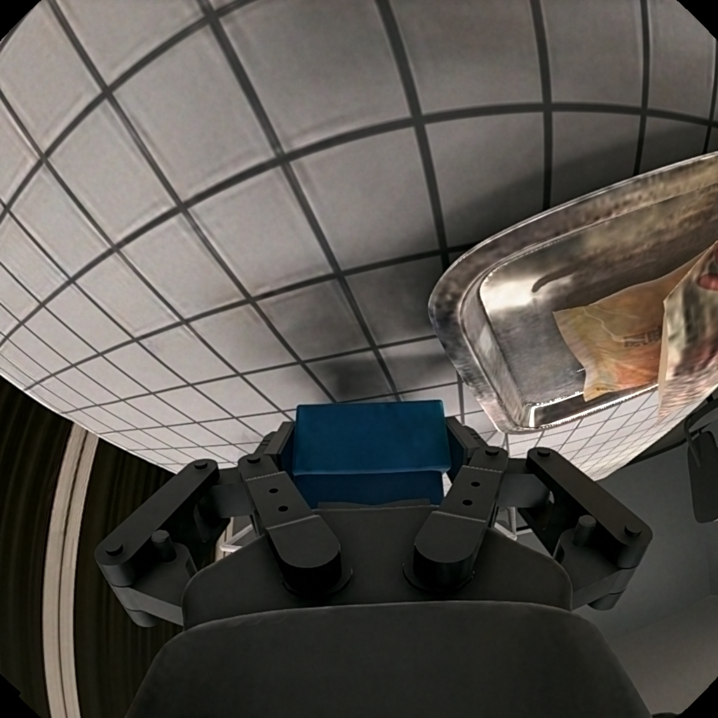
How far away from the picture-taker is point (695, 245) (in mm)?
86

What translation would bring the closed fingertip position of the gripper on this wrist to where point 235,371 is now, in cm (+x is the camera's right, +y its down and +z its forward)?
(-7.2, -3.1, 1.8)

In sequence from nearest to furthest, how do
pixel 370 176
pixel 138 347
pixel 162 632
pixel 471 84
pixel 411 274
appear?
pixel 471 84 < pixel 370 176 < pixel 411 274 < pixel 138 347 < pixel 162 632

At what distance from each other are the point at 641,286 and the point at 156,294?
20.6 cm

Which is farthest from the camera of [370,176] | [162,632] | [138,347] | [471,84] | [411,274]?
[162,632]

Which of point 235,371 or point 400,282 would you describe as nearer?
point 400,282

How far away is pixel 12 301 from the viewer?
109 millimetres

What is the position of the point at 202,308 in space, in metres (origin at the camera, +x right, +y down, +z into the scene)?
(-0.066, -0.022, 0.129)

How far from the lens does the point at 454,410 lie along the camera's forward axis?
216mm

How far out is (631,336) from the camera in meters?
0.10

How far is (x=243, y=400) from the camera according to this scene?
19.7 cm

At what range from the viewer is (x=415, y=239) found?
105 millimetres

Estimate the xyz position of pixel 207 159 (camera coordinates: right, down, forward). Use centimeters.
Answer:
(-4.4, -5.8, 7.7)

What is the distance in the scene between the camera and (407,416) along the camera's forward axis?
140 mm

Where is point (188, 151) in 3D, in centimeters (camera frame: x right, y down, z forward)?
(-4.9, -6.0, 7.4)

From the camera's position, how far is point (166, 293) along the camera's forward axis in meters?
0.12

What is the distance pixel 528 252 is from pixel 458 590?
10.5cm

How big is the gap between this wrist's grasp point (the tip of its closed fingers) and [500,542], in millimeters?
93

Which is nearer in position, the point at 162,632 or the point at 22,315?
the point at 22,315

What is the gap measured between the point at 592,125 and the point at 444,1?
0.06 metres

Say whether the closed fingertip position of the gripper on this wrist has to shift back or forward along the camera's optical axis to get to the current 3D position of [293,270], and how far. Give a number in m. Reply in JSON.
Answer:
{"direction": "back", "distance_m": 0.037}

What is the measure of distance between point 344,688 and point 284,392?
17.8 centimetres

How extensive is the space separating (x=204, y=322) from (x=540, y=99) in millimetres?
151

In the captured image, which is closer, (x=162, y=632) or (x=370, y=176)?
(x=370, y=176)

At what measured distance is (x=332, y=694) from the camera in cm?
1.6

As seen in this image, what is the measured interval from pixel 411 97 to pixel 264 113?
0.127 feet

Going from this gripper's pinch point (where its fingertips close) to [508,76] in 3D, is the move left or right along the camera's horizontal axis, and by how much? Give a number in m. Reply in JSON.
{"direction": "right", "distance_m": 0.034}
